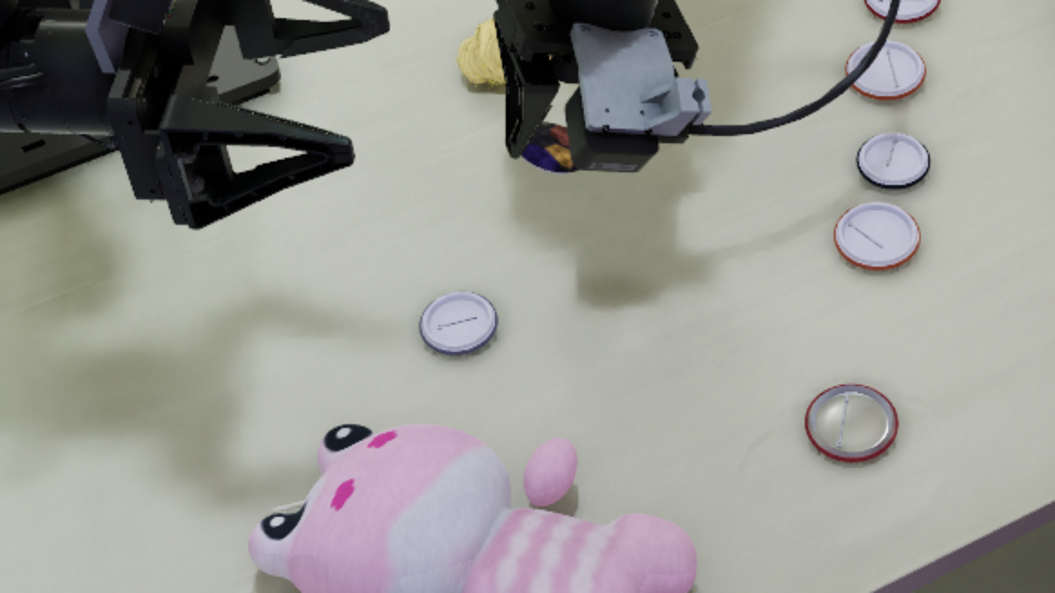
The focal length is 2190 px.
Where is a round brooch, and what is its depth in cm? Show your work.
Location: (887, 169)
Endpoints: (856, 161), (929, 161)
Size in the image = 929 − 856 = 73 px
True size ≈ 4.4 cm
Distance = focal length × true size ÷ size in the image = 2190 × 4.4 ÷ 73 = 132.0 cm
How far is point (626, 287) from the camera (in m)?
1.26
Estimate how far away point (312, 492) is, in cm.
110.7
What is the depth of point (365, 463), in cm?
109.1
